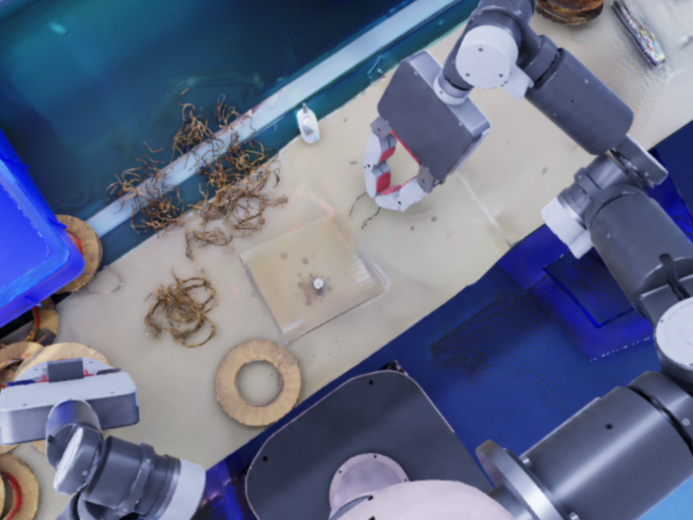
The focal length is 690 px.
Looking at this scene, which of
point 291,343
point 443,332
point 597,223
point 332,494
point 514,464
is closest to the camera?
point 514,464

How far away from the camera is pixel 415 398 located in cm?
162.8

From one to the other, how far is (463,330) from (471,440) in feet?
0.981

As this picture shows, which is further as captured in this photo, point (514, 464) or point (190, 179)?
point (190, 179)

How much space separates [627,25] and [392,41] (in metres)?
0.409

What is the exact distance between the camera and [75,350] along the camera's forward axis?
3.408 ft

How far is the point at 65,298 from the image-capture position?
1131 mm

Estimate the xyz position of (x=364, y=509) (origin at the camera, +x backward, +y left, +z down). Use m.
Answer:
(-0.686, -0.018, 0.252)

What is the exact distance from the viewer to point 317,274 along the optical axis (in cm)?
112.9

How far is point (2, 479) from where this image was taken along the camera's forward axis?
3.522 feet

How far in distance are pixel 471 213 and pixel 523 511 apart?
637 mm

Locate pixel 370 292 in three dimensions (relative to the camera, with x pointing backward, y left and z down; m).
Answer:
(-1.121, -0.039, 0.054)

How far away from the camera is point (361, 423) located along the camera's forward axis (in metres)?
1.619

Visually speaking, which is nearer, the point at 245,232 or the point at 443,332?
the point at 245,232

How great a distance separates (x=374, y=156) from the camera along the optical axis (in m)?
1.054

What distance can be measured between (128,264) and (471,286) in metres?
1.065

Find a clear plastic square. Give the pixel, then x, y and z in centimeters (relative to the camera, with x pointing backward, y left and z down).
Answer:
(302, 261), at (-113.4, 7.2, 0.2)

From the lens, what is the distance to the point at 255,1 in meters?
1.260
